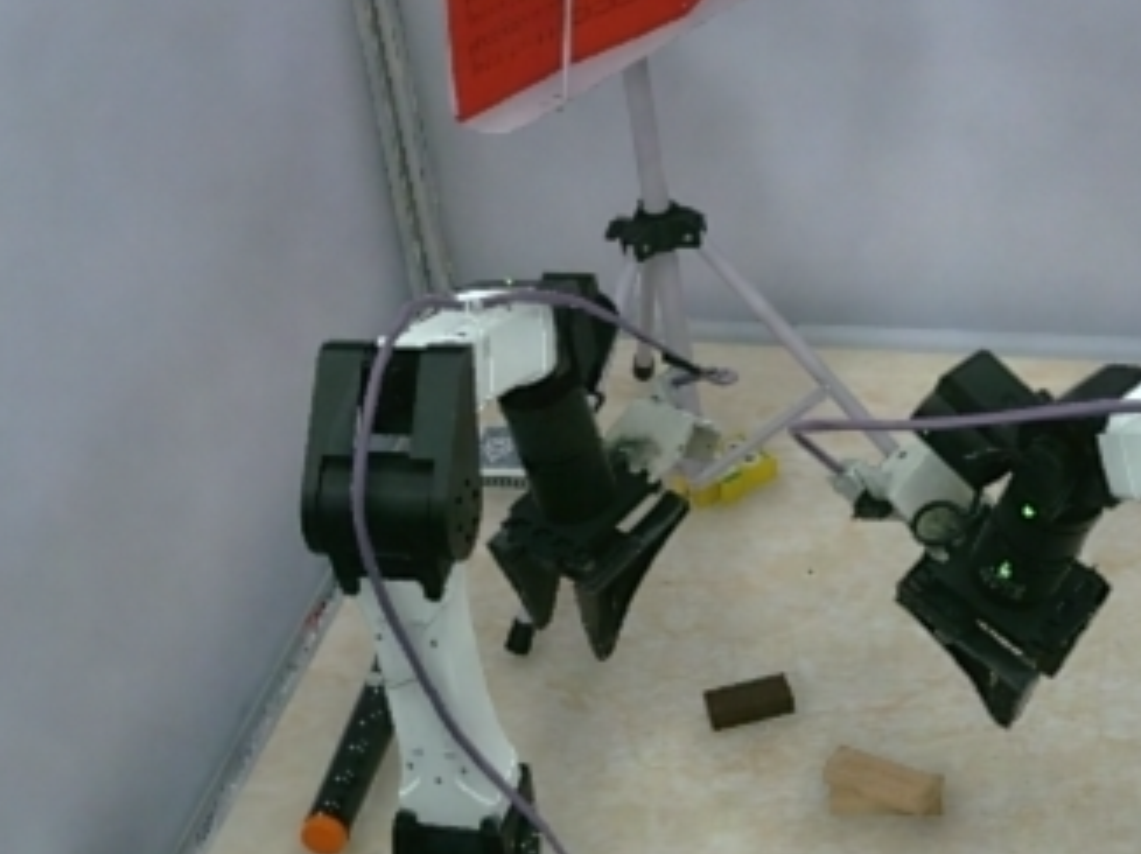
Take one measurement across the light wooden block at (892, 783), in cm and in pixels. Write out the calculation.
True size ~ 7.9 cm
Opposite edges: (826, 761), (934, 797)
Size in pixels = sqrt((934 - 826)**2 + (797 - 761)**2) = 114 px
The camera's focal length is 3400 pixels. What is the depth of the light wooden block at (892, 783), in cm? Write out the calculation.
Distance = focal length * true size / size in pixels = 3400 * 7.9 / 114 = 235.6 cm
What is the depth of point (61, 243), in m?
2.257
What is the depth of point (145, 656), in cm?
240.3
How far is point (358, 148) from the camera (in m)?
2.745
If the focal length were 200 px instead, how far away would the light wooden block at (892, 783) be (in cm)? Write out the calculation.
Distance = focal length * true size / size in pixels = 200 * 7.9 / 114 = 13.9 cm
